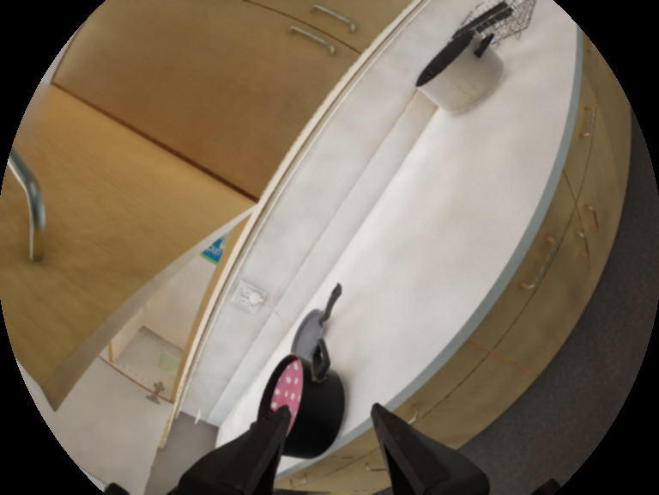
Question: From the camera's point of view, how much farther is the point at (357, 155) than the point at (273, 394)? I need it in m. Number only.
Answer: 0.248

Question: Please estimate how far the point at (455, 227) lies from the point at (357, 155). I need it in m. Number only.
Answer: 0.488

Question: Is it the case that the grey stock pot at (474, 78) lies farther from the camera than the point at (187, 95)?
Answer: yes

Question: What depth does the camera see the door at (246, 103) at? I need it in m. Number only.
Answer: 0.364

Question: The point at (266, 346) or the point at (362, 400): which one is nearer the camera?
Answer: point at (362, 400)

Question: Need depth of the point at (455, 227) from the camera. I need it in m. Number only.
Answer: 0.388

